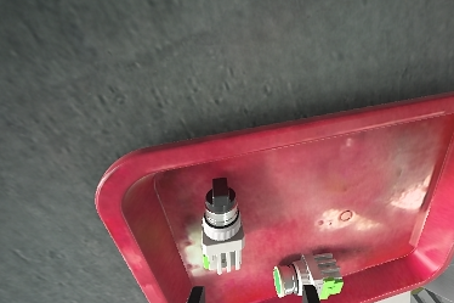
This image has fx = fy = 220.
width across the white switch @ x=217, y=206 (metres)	0.03
